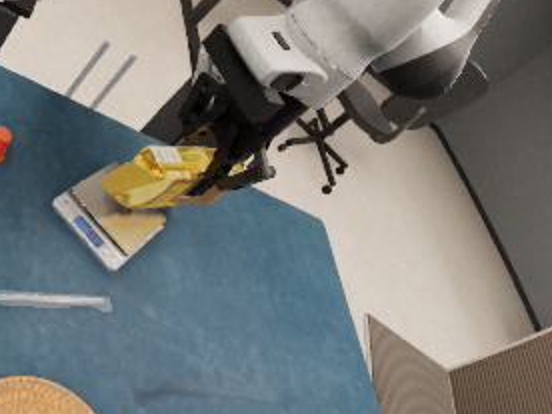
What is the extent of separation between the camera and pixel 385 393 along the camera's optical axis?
1336 mm

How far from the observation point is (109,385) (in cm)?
45.8

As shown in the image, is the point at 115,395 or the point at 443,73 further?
the point at 443,73

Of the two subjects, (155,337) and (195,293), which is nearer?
(155,337)

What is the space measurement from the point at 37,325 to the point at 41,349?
24 millimetres

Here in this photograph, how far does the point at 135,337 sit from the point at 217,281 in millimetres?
171

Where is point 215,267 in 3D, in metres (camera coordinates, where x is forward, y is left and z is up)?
(0.679, 0.081, -0.080)

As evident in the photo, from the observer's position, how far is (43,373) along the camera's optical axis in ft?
1.352

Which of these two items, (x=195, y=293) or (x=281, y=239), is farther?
(x=281, y=239)

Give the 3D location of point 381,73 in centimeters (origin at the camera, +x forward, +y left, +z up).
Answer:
(52.5, -11.1, 14.2)

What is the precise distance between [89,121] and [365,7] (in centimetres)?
41.3

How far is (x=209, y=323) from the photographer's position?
2.003 ft

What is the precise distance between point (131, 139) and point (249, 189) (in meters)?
0.234

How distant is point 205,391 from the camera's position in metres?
0.543

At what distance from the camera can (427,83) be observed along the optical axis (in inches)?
19.53

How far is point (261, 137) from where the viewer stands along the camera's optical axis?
1.616 ft

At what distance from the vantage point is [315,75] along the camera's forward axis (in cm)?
42.8
